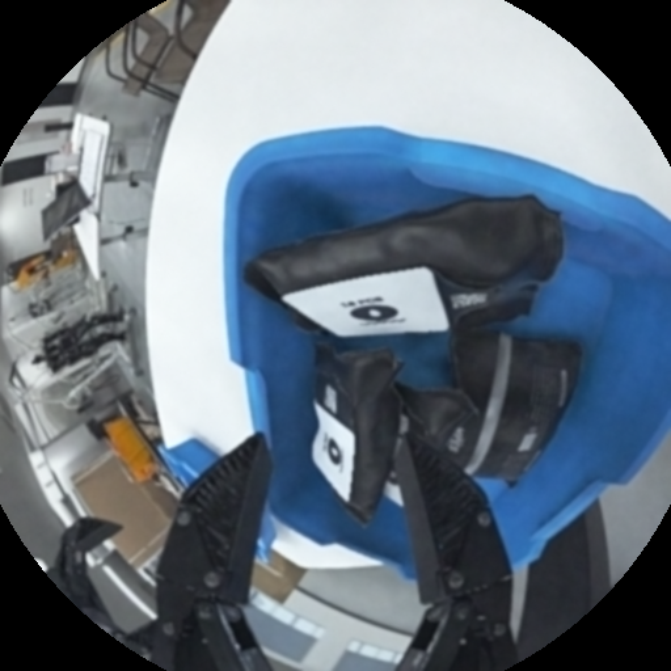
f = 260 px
The orange bin near (121, 431) lies at roughly 998 mm from the camera.
Measured from the camera, the black package near (375, 418) is 145 mm away.
The camera is separated from the surface at (174, 345) by 339 mm.
The surface at (372, 155) sits 71 mm from the camera.
The surface at (311, 171) has a depth from the camera of 94 mm.
When the surface at (262, 535) and the surface at (459, 157) are compared by distance to the camera, the closer is the surface at (459, 157).
From the surface at (174, 345) to the orange bin near (121, 431) it is 1245 mm.
